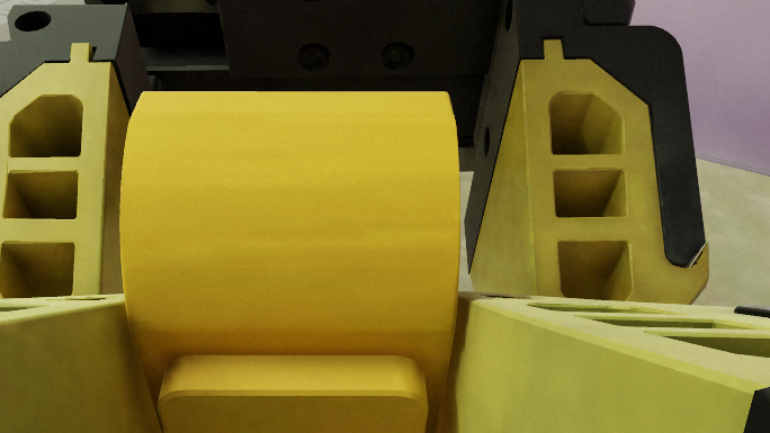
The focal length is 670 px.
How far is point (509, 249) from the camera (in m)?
0.110
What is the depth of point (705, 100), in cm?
55.4
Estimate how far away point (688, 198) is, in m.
0.098
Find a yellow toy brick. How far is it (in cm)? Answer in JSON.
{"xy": [341, 337], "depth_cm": 6.5}
